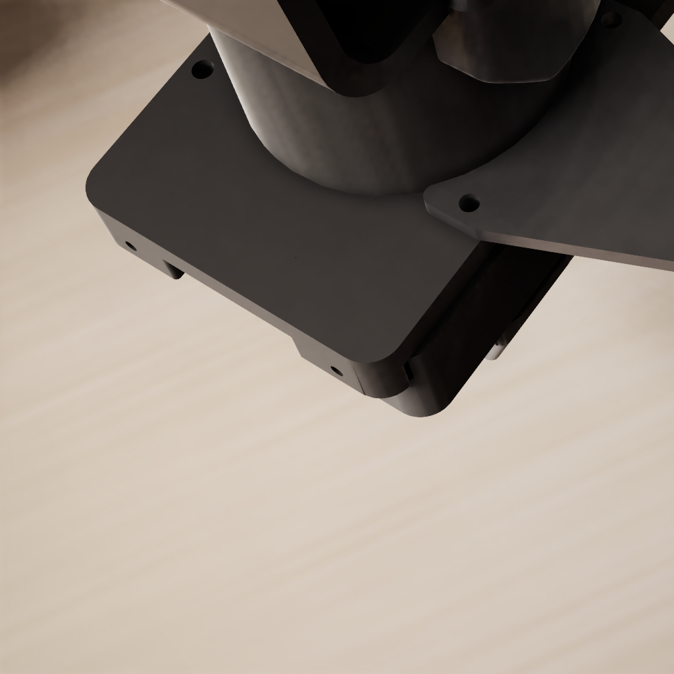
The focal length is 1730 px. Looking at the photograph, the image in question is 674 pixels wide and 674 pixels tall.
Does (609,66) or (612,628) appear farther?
(612,628)

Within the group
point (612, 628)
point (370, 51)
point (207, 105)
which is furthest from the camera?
point (612, 628)

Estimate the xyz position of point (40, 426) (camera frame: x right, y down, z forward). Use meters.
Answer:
(-0.071, 0.021, 0.414)

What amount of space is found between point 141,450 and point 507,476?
0.284ft

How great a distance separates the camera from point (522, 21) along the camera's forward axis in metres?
0.239

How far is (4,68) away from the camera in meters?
0.452

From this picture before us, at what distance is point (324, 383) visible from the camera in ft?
1.350

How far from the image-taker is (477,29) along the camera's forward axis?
0.770 ft

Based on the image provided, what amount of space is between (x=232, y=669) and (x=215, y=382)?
0.069 m

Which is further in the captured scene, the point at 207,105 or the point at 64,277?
the point at 64,277

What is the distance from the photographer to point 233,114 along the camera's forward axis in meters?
0.290

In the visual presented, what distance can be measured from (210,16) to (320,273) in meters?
0.057

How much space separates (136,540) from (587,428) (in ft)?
0.354

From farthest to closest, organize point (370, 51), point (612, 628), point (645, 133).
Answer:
point (612, 628)
point (645, 133)
point (370, 51)

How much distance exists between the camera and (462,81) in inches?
10.00

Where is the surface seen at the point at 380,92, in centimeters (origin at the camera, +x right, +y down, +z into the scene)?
(0.6, -3.6, 25.2)

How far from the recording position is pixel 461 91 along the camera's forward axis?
256 millimetres

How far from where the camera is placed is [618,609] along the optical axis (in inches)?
15.16

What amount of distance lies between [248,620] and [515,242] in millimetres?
156

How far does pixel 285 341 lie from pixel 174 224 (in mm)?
136

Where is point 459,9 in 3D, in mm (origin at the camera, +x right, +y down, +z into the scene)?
(16, -44, 232)

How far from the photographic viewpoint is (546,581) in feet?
1.276

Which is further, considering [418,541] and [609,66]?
[418,541]
